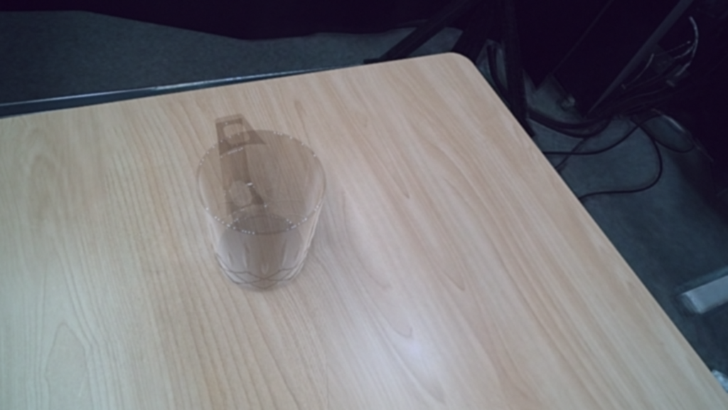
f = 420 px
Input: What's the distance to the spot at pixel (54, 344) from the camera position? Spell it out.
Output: two hundred seventy-five millimetres
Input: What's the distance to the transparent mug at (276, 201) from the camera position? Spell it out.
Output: three hundred thirty-nine millimetres
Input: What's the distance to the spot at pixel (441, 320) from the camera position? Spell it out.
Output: three hundred thirty-nine millimetres
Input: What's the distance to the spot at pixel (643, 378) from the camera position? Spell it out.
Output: three hundred forty-nine millimetres
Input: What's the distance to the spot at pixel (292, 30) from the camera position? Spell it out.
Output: one thousand four hundred ten millimetres
